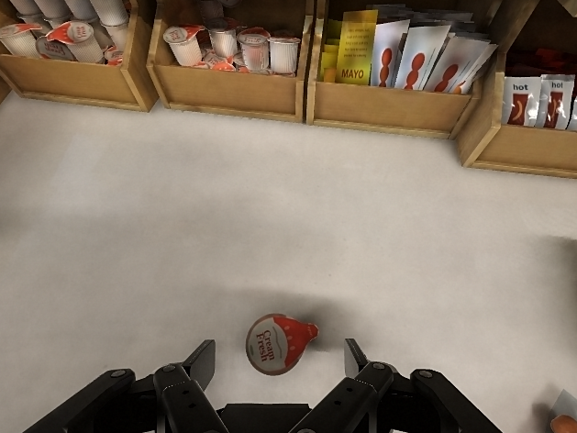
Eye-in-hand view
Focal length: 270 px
Query: Estimate how far the creamer cup @ (276, 347) lies from the surface at (419, 33) in the physical scene. Use a full sentence.
Result: The Euclidean distance from the surface at (419, 33) to the creamer cup @ (276, 347) measures 27.3 centimetres.
Query: What's nearer the camera in this picture, the surface at (410, 48) or the creamer cup @ (276, 347)? Use a full sentence.
Result: Between the surface at (410, 48) and the creamer cup @ (276, 347), the lens is nearest to the creamer cup @ (276, 347).
Query: Depth order question: does the surface at (106, 164) come after the surface at (340, 322) going away from the camera?
Result: Yes
Query: Quick check: how far is the surface at (238, 135) from the surface at (328, 149)? Use a full sentence.
Result: A string stretched from the surface at (238, 135) to the surface at (328, 149) would measure 10.1 centimetres.
Query: I need the actual distance from the surface at (497, 48) to the surface at (106, 164), not the on-screen one. Use a full sentence.
Result: The straight-line distance between the surface at (497, 48) and the surface at (106, 164) is 38.6 centimetres.
Query: Quick one: depth of the surface at (328, 149)? Use a full sentence.
Result: The photo places the surface at (328, 149) at a depth of 29.1 centimetres.
